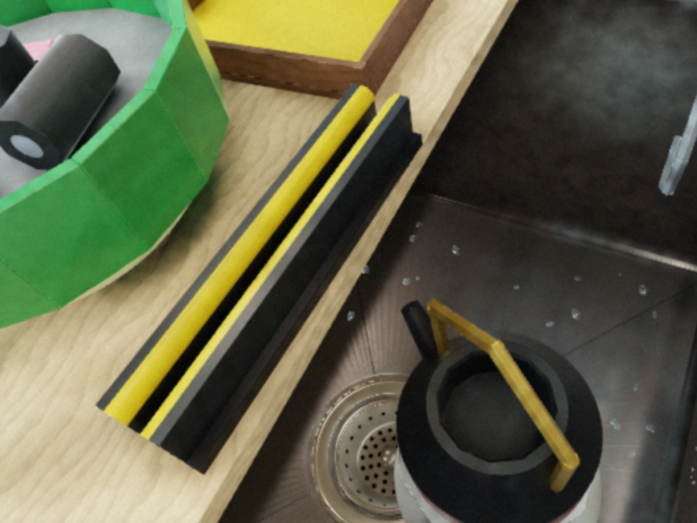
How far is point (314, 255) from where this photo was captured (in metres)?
0.190

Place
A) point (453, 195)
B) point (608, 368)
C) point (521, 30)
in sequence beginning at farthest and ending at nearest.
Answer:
point (453, 195), point (608, 368), point (521, 30)

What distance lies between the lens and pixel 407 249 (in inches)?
18.68

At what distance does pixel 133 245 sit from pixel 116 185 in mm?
22

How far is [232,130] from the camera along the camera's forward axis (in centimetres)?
25.8

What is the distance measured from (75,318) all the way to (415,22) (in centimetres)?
20.6

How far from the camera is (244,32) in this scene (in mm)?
294

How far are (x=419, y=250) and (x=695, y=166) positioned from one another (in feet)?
0.693

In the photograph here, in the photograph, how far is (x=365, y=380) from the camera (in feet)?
1.371

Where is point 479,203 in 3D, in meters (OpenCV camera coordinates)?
(0.116, -0.052, 0.481)

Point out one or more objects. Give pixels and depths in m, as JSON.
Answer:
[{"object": "kettle", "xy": [542, 443], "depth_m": 0.237}, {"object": "black cylinder", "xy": [59, 124], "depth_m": 0.180}]

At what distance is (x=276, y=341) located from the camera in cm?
18.3

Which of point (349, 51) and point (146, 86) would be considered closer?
point (146, 86)

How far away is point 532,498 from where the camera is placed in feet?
0.778

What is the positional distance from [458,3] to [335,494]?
0.314 metres

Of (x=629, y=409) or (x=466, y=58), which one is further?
(x=629, y=409)

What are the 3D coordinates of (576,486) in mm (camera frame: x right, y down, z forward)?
(102, 101, 243)

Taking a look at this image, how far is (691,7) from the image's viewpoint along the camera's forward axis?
0.907 feet
